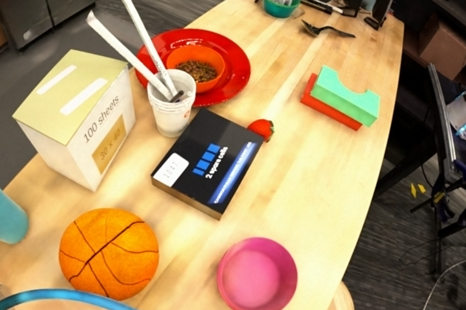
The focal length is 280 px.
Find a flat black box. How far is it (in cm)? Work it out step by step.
Location: (218, 174)
Opposite edges: (174, 142), (242, 180)
Apparent span = √((242 - 174)² + (180 - 142)²) = 78 px
True span ≈ 13.1 cm
Depth = focal length · true span / apparent span = 280 · 13.1 / 78 = 47.0 cm
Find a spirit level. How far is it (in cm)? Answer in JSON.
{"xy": [311, 4], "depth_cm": 84.3}
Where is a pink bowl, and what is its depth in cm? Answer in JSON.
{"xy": [242, 273], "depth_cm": 41.4}
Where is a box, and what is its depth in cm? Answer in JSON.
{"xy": [66, 130], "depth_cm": 33.5}
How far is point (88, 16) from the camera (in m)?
0.313
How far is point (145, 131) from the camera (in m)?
0.531
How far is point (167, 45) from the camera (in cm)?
64.3
